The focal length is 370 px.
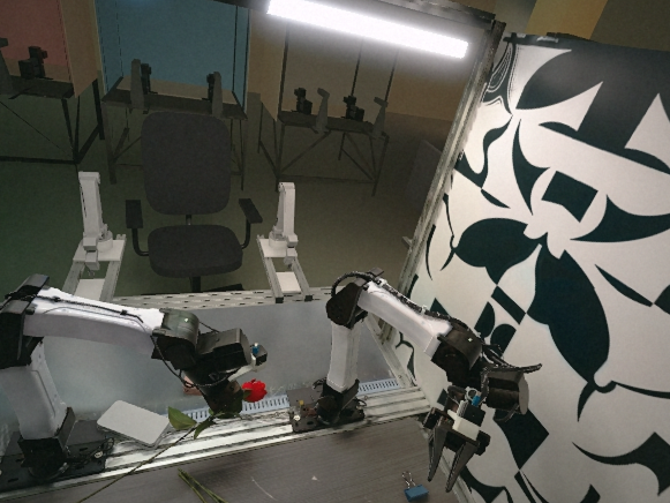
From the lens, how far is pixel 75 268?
1.285 metres

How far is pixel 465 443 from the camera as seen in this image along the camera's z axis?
59.8cm

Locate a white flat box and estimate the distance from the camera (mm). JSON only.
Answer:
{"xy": [144, 422], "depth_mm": 867}

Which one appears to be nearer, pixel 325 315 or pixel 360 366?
pixel 360 366

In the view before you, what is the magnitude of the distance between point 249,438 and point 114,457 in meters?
0.290

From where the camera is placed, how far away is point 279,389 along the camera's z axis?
41.17 inches

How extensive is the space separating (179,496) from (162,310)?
0.432 meters

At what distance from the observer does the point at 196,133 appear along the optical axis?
6.695ft

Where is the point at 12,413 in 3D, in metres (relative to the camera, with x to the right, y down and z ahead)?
(-0.740, 0.372, 0.855)

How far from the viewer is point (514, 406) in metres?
0.610

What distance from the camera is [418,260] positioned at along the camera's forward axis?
1.129 meters

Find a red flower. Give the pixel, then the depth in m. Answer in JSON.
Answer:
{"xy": [258, 388], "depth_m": 0.830}

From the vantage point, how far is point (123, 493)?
76.3cm

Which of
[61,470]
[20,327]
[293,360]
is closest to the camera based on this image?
[20,327]

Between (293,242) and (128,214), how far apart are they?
3.177 feet

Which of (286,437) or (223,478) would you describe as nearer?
(223,478)

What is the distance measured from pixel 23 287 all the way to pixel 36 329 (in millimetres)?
83

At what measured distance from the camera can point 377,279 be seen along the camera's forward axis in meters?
0.750

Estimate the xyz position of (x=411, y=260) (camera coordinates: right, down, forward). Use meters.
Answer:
(0.229, 0.027, 1.122)
